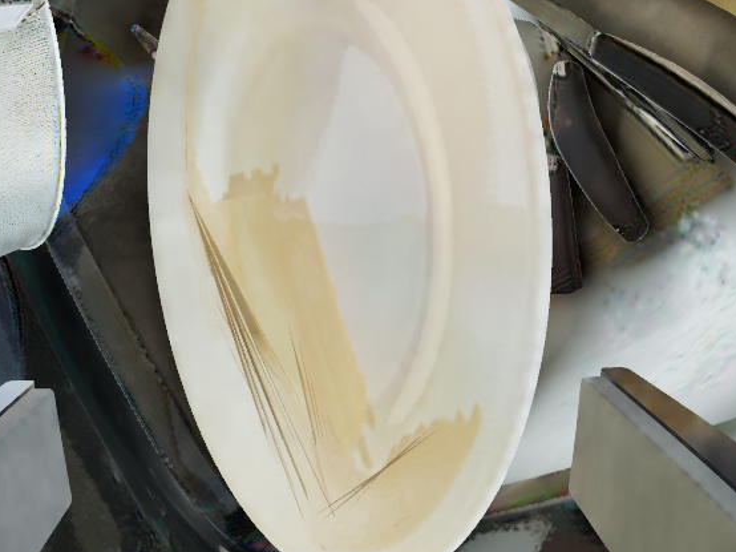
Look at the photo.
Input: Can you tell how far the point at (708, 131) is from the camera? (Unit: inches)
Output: 8.8 in
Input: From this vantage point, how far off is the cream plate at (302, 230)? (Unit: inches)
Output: 9.8 in
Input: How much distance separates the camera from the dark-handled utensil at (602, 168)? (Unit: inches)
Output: 10.4 in
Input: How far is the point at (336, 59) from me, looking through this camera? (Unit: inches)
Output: 8.7 in
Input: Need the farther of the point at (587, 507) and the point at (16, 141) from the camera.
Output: the point at (16, 141)
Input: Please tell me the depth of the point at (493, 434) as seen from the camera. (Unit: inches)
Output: 5.9 in
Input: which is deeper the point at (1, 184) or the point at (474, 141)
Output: the point at (1, 184)
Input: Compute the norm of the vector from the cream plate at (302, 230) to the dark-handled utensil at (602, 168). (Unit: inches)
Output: 4.8 in
